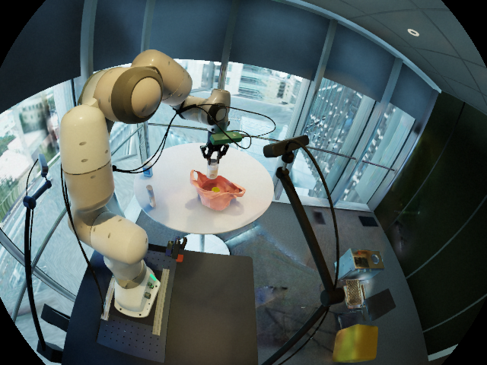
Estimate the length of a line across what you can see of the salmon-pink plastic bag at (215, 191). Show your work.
Real size ≈ 23.6 cm
Endpoints: (189, 178), (231, 199)
Size in pixels = √((231 − 189)² + (199 − 178)²) = 47 px
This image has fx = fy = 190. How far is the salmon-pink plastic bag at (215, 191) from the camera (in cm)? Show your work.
Depth = focal length × real size ÷ size in pixels = 190 × 23.6 ÷ 47 = 95.4 cm
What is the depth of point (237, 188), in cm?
100.9
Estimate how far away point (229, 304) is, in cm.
60.4
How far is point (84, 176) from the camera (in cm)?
24.0
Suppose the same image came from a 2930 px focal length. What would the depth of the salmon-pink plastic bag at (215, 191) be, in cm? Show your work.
Depth = focal length × real size ÷ size in pixels = 2930 × 23.6 ÷ 47 = 1471.2 cm
